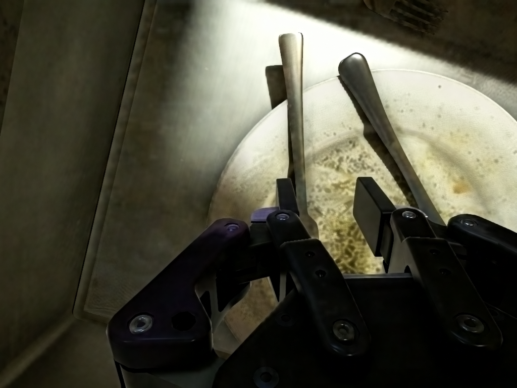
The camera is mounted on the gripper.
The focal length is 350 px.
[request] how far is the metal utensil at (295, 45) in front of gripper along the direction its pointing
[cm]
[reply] 11.1
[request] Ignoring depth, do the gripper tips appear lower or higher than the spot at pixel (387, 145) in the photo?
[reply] lower
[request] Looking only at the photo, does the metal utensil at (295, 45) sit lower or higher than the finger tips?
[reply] higher
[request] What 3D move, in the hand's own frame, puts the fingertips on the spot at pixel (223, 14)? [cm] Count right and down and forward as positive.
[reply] (-5.7, -8.4, 15.1)
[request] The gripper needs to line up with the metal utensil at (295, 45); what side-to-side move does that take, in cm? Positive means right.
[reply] -0.4
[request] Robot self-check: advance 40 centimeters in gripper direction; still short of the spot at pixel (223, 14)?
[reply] no
